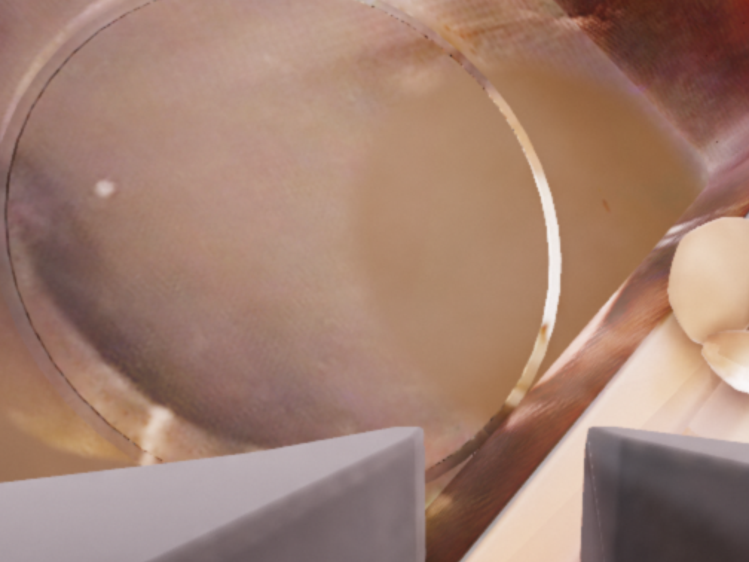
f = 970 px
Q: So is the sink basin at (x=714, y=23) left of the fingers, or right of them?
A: right
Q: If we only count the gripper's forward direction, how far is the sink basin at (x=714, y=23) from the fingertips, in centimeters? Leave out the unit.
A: 41.0
